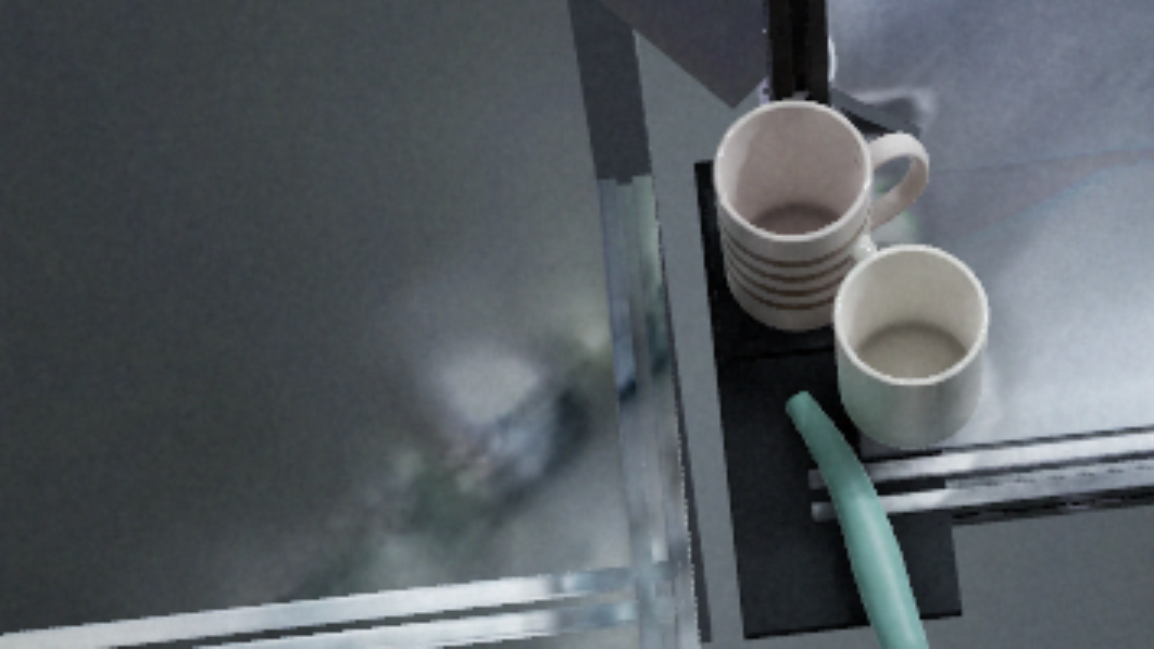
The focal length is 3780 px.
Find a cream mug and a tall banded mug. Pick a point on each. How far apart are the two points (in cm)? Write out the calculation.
Cream mug: pixel (888, 340), depth: about 197.5 cm
Tall banded mug: pixel (767, 226), depth: about 200.0 cm
Difference across the image: about 8.7 cm
Depth difference = 200.0 - 197.5 = 2.5 cm
Distance = sqrt(difference across the image^2 + depth difference^2) = sqrt(8.7^2 + 2.5^2) = 9.1 cm
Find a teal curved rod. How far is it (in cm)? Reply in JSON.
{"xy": [898, 614], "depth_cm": 189.2}
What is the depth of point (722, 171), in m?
1.904
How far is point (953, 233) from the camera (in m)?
2.009
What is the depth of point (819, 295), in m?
1.939
